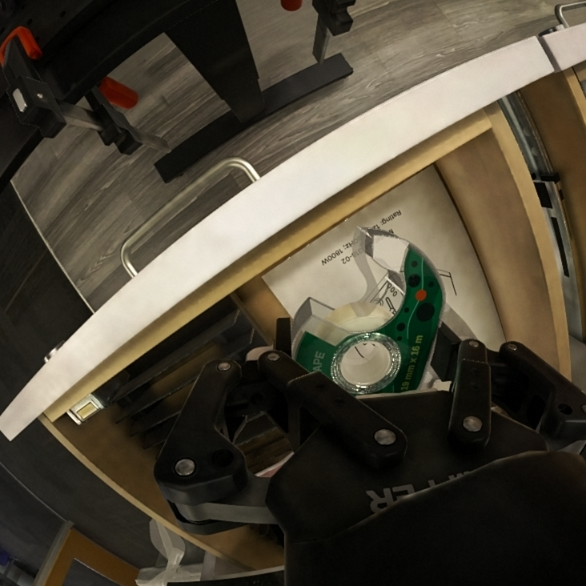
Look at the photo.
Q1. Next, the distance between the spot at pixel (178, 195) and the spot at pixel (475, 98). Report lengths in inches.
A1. 6.4 in

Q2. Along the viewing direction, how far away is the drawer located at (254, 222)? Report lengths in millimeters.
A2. 106 mm

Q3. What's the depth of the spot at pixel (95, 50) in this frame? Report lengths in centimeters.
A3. 12.7 cm

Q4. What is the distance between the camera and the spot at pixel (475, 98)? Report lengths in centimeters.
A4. 9.0 cm

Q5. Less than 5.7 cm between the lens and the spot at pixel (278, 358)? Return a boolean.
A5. false

